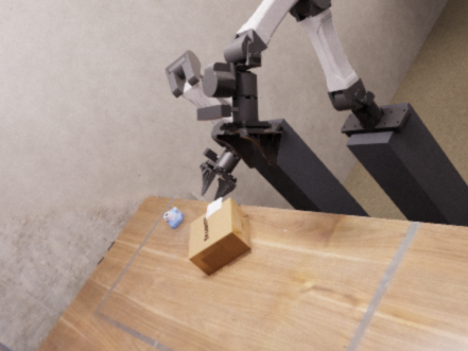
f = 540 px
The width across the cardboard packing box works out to 0.2 metres.
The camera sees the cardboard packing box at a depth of 1.4 metres.
